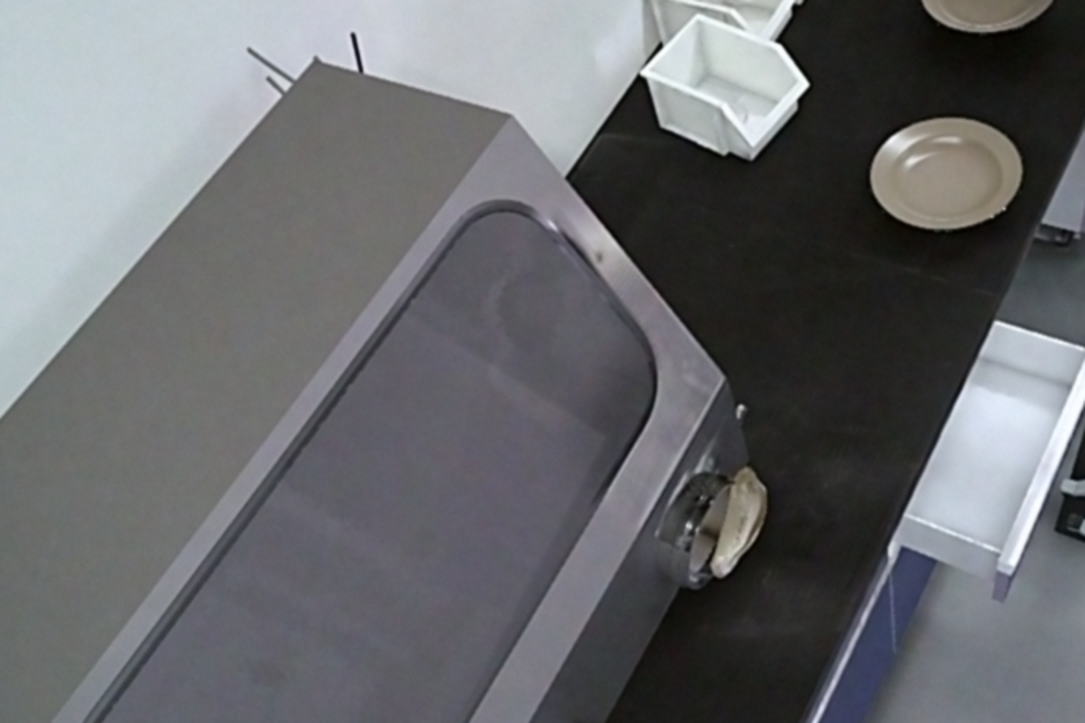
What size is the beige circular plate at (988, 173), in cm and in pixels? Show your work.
True span: about 22.7 cm
Edge pixels: (869, 175), (1023, 175)
Span in the image = 1023 - 869 = 154 px
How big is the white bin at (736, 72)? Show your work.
True span: about 24.7 cm
Edge pixels: (654, 56), (790, 117)
Span in the image = sqrt((790 - 654)^2 + (117 - 56)^2) = 149 px
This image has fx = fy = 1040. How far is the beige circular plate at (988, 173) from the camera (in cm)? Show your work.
Distance from the camera = focal length * true span / span in the image = 1040 * 22.7 / 154 = 153.3 cm
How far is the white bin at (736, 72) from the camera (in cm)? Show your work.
Distance from the camera = focal length * true span / span in the image = 1040 * 24.7 / 149 = 172.4 cm
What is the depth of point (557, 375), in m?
1.07
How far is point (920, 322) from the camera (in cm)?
152.1
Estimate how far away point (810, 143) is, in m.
1.73
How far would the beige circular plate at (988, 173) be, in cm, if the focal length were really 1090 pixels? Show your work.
Distance from the camera = focal length * true span / span in the image = 1090 * 22.7 / 154 = 160.7 cm
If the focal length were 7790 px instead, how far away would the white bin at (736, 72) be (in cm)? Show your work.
Distance from the camera = focal length * true span / span in the image = 7790 * 24.7 / 149 = 1291.4 cm
